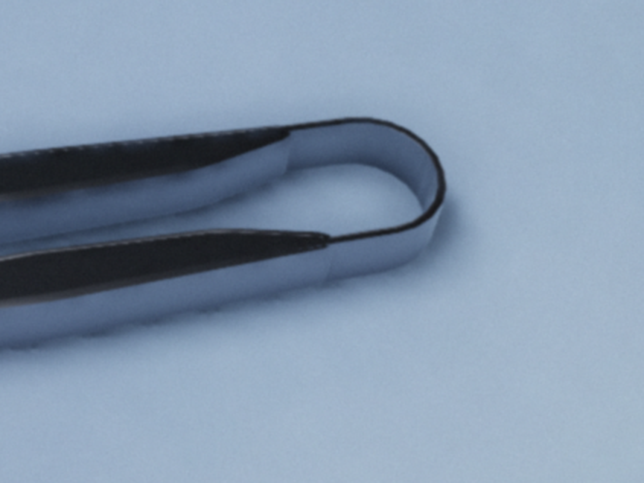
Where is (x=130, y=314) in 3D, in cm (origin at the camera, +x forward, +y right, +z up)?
(15.9, -2.3, -0.9)

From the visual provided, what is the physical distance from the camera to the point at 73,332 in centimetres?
15.8

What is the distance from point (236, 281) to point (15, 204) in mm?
28

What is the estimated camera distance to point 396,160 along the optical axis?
181 millimetres

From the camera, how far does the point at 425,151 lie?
0.17 metres

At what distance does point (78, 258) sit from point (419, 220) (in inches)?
1.71

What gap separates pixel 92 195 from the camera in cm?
16.4

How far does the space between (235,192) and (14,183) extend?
3.0cm

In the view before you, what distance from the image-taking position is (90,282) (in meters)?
0.15

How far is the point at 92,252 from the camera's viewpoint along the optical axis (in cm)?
15.7

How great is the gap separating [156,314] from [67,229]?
1.7cm

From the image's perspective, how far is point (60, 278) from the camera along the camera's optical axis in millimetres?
154

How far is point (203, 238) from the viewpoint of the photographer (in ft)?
0.53

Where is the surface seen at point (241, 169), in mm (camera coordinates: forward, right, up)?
(172, -11, 10)

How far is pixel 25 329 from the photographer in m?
0.15

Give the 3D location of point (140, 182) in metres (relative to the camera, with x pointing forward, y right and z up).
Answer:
(0.165, -0.023, 0.008)
